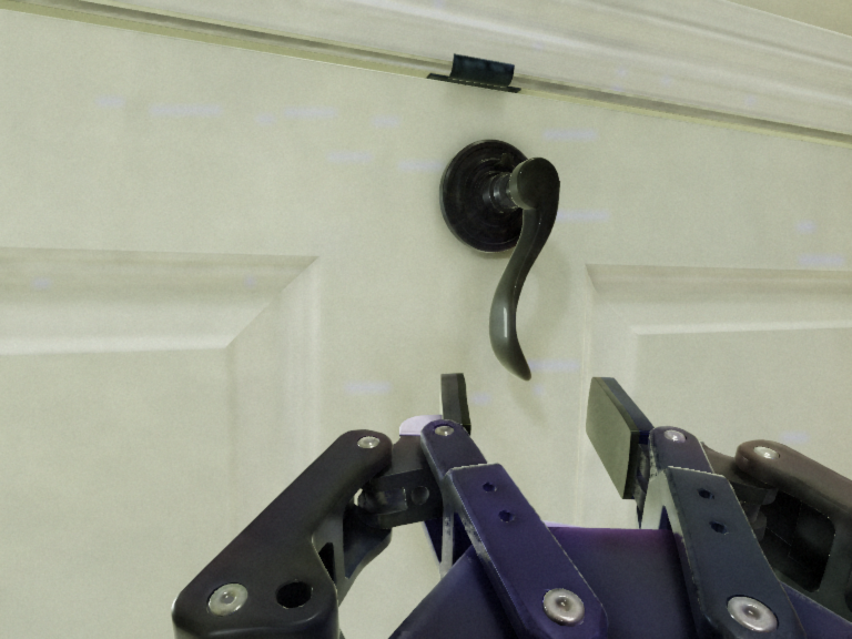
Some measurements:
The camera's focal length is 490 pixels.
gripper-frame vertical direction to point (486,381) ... down
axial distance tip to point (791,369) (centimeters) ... 23
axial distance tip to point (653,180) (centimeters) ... 20
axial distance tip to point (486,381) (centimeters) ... 13
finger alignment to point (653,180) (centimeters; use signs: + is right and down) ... (12, -7)
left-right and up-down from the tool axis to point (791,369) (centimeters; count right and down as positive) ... (26, 8)
